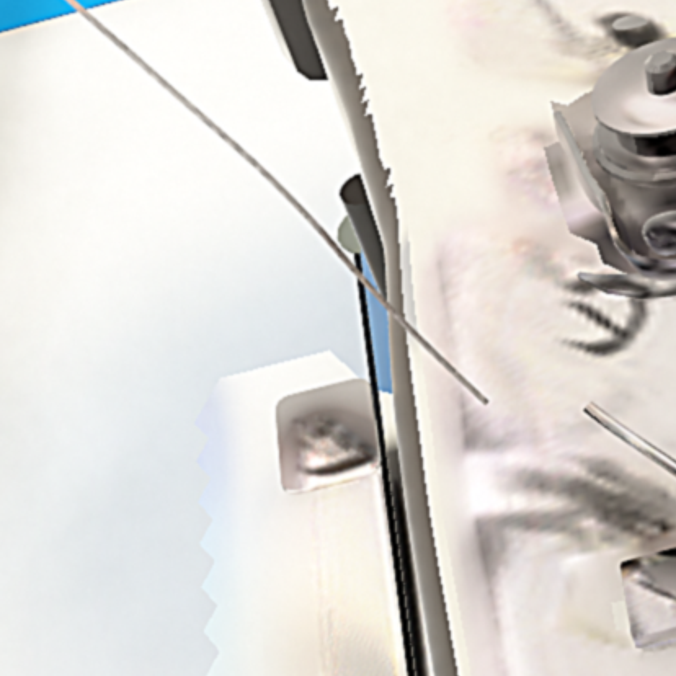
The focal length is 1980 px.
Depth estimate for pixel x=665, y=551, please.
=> 27.6 centimetres
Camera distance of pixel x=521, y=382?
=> 30.7 centimetres
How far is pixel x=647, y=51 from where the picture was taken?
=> 32.4 centimetres
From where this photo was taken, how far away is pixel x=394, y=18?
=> 37.8 centimetres
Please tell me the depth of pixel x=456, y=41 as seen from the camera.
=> 36.2 centimetres
